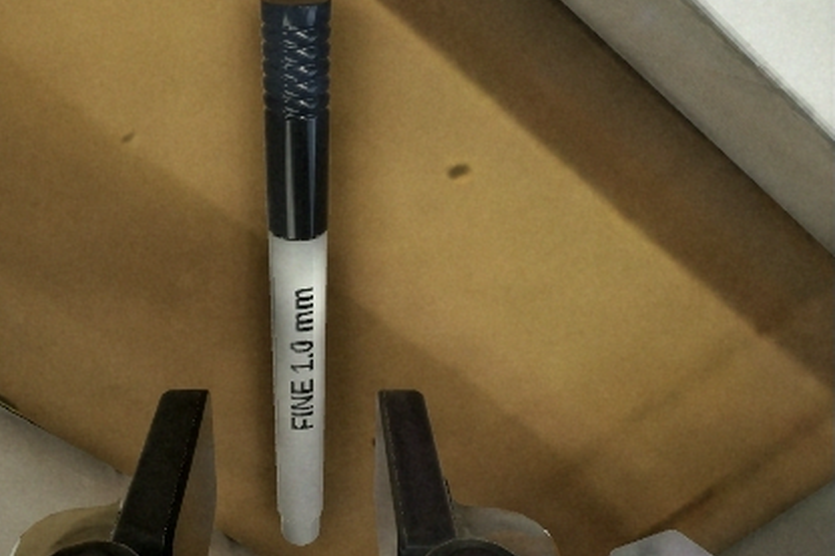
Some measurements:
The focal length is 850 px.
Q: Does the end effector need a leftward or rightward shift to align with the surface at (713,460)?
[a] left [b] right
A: [b]
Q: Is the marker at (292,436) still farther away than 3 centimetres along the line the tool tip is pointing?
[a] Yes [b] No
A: [a]
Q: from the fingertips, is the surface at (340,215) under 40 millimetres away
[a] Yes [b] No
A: [b]
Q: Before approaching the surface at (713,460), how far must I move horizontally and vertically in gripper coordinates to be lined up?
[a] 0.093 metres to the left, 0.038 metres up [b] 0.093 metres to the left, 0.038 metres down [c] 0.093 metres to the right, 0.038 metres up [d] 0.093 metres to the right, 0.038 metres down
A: [d]
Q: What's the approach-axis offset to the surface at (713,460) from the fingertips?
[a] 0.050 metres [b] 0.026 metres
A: [a]
